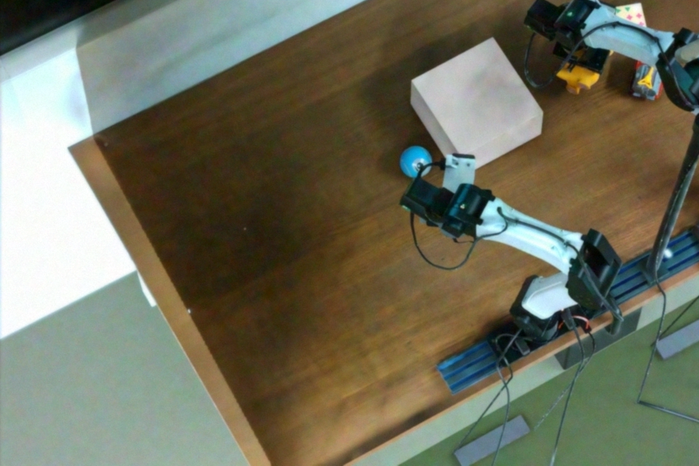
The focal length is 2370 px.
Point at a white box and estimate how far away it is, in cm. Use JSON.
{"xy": [486, 127], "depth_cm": 447.2}
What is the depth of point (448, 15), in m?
4.68
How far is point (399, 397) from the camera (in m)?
4.37
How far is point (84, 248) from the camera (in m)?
5.02
